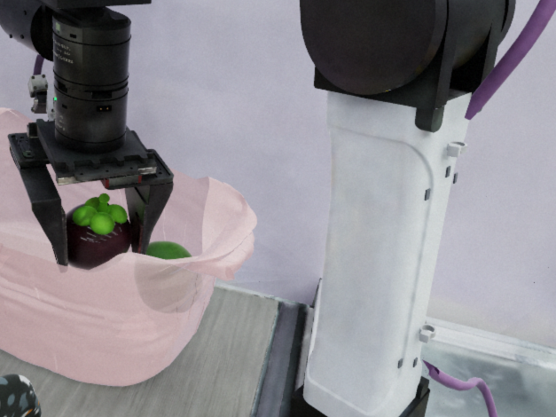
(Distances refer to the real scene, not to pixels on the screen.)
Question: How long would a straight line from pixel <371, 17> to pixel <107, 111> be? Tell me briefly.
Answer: Approximately 27.2 cm.

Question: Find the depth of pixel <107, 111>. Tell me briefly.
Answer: Pixel <107, 111> sits about 43.1 cm away.

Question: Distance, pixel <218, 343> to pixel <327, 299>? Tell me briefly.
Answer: Straight line: 28.1 cm.

